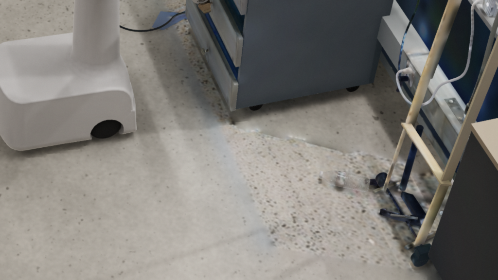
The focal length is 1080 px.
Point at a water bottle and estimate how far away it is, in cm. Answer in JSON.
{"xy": [337, 179], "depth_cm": 412.4}
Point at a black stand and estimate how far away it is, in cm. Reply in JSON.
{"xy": [417, 213], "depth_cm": 406.8}
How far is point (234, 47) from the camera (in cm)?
407.2
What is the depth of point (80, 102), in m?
4.010
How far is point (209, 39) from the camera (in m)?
4.368
